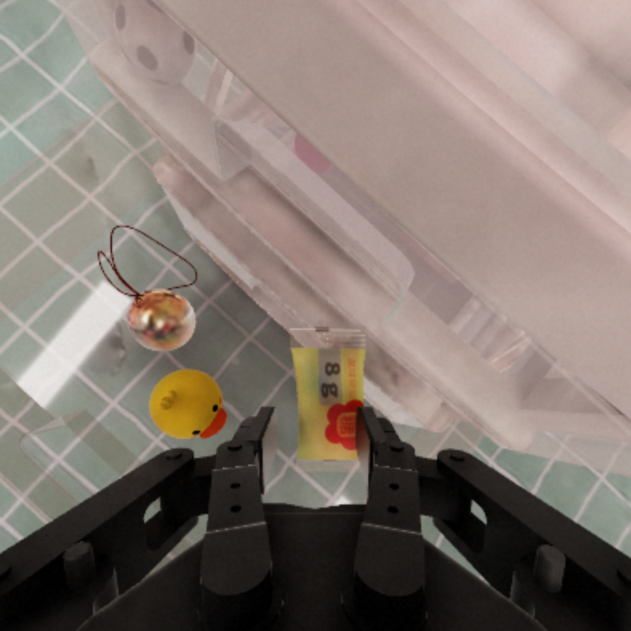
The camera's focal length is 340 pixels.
the yellow candy packet at pixel <325, 386> to the round yellow rubber chick at pixel <191, 409> straight line:
6 centimeters
viewer distance to the spot at pixel <199, 418>:
14 centimeters
deeper object, the round yellow rubber chick at pixel <191, 409> vs the spot at pixel <218, 574>:
The round yellow rubber chick at pixel <191, 409>
the yellow candy packet at pixel <325, 386> depth (from camera):
16 centimeters
the shiny round bell at pixel <152, 325> depth from viewpoint:
15 centimeters
